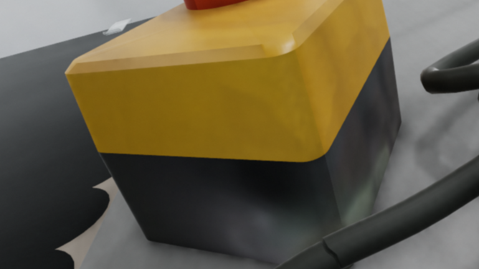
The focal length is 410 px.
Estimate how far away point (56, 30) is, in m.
0.51
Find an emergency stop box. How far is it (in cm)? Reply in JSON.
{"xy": [261, 129], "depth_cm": 8.5}
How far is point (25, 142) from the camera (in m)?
0.24
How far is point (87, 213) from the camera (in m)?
0.16
